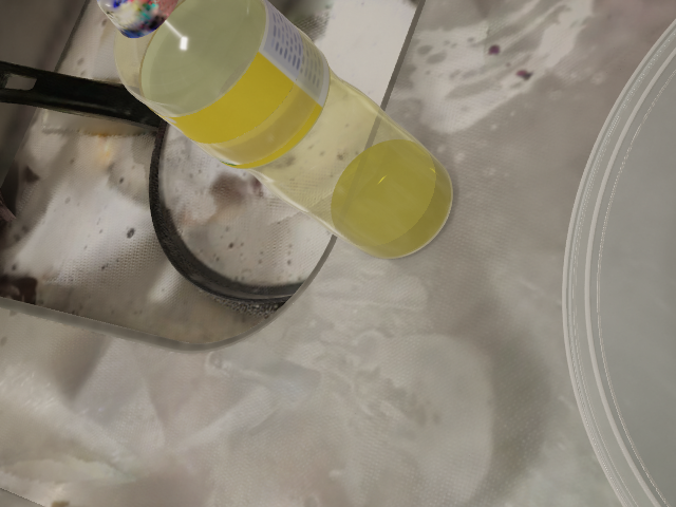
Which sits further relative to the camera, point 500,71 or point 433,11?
point 433,11

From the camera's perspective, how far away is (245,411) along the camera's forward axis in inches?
24.49

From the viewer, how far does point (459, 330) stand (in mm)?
568

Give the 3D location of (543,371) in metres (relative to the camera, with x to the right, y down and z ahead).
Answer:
(0.094, 0.054, 0.534)

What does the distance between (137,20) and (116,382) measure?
289 mm

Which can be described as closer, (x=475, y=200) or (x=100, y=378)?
(x=475, y=200)

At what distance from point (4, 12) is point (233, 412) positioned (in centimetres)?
58.0

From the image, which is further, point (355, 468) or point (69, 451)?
point (69, 451)

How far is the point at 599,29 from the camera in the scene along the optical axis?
59.4cm

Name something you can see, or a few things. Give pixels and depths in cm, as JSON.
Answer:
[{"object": "yellow dish soap bottle", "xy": [284, 131], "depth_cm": 49.5}]

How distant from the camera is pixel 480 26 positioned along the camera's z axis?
2.096ft

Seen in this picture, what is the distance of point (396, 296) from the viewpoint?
1.959 ft

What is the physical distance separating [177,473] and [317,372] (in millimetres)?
98

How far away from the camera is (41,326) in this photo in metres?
0.74

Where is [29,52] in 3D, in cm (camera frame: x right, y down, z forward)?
(-28.5, -18.6, 107.9)

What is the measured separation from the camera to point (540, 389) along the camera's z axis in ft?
1.74

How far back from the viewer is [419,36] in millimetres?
661

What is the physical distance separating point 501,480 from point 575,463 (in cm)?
3.6
